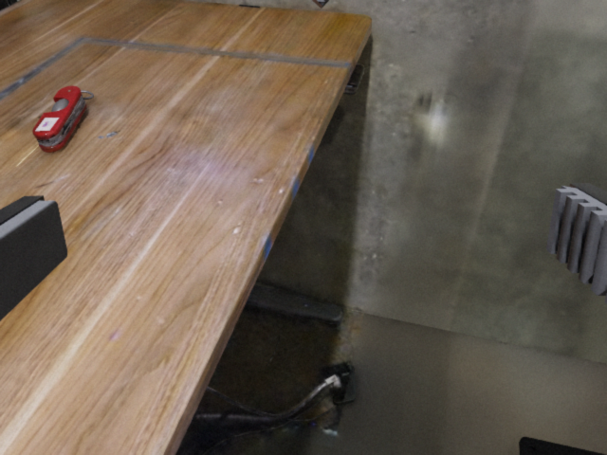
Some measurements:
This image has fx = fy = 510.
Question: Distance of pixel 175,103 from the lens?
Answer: roughly 0.723 meters

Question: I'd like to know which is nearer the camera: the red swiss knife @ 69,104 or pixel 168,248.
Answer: pixel 168,248

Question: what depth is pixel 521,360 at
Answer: roughly 1.397 meters

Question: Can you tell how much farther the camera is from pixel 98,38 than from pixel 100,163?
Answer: roughly 0.287 meters

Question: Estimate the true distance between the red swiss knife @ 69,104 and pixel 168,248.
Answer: roughly 0.292 meters

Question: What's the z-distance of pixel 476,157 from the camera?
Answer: roughly 1.086 meters

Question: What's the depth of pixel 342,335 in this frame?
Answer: roughly 1.473 meters

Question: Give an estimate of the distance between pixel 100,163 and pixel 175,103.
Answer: roughly 0.158 meters

